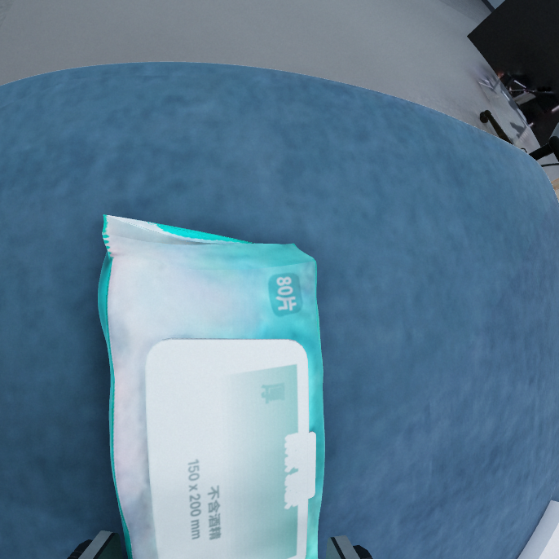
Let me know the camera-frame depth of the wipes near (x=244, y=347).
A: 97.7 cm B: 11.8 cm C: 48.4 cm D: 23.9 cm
B
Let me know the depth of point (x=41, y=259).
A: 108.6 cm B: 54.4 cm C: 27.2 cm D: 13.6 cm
D
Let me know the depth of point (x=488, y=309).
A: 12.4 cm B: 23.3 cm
B
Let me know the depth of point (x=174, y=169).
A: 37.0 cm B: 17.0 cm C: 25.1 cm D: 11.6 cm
B
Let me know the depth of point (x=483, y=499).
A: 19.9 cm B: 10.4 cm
A
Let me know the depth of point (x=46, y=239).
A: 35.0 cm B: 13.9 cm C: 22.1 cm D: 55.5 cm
B
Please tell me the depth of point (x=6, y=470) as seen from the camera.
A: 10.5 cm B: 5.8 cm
A
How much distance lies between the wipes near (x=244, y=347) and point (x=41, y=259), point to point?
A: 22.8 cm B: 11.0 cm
B
